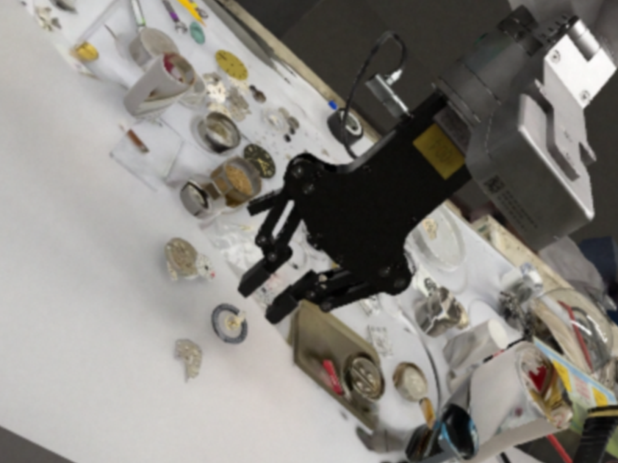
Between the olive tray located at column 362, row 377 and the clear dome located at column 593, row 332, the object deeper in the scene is the clear dome.
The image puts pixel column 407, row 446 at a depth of 19 in.
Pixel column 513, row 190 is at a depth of 9 in.
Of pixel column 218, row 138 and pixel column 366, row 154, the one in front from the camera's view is pixel column 366, row 154.
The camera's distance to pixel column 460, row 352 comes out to 22 in.
